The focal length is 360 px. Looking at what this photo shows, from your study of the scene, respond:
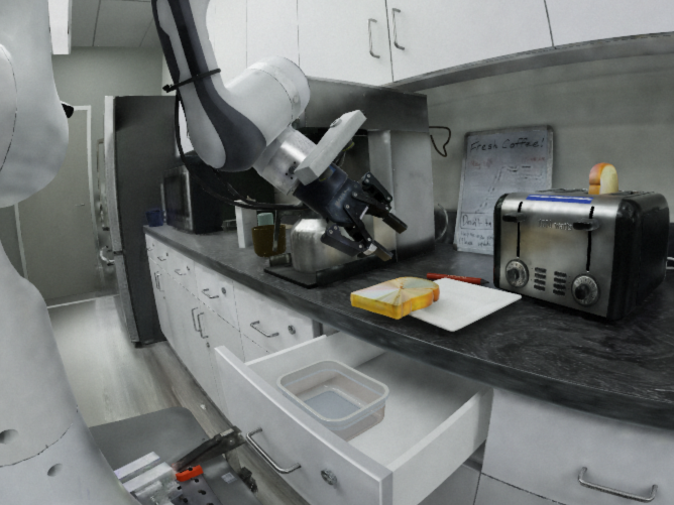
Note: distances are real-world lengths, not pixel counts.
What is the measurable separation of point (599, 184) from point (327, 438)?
0.557m

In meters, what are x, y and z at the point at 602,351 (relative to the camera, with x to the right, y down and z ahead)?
(0.335, 0.137, 0.366)

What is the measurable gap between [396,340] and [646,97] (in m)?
0.805

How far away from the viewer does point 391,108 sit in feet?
2.755

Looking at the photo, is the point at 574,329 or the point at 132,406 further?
the point at 132,406

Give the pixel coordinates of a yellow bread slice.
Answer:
(410, 296)

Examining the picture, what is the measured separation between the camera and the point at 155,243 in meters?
1.951

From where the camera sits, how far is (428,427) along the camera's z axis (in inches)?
21.36

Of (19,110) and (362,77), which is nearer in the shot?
(19,110)

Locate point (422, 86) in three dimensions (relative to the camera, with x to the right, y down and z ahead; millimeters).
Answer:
(268, -522, 1037)

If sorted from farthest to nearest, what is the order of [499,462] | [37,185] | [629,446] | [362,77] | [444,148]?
[444,148] → [362,77] → [499,462] → [629,446] → [37,185]

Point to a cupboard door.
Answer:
[447, 17]

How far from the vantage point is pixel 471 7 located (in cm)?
58.4

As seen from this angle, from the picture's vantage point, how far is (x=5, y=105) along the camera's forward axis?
12.5cm

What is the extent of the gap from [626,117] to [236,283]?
1125 millimetres

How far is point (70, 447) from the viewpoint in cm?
16.2

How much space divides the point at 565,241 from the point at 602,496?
37.9 centimetres

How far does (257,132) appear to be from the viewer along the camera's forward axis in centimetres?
37.9

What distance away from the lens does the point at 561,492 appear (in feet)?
1.147
